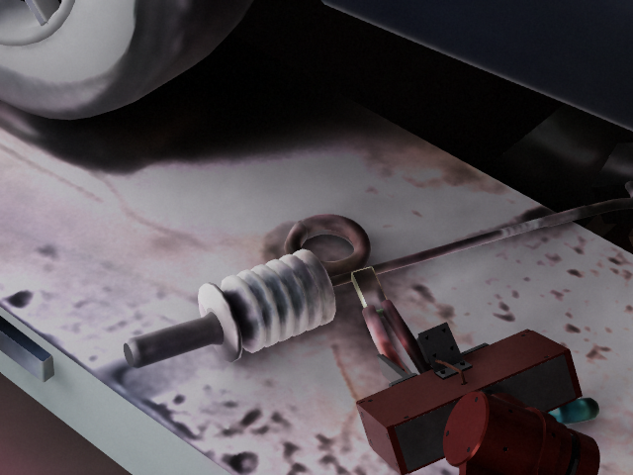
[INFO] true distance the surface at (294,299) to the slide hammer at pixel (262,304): 0.1 feet
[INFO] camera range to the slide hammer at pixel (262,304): 4.1 feet
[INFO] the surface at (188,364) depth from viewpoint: 4.2 feet
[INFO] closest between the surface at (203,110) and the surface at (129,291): the surface at (129,291)
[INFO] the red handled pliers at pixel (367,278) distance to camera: 4.2 feet
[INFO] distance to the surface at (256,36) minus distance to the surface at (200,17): 4.2 feet
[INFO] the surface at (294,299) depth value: 4.1 feet
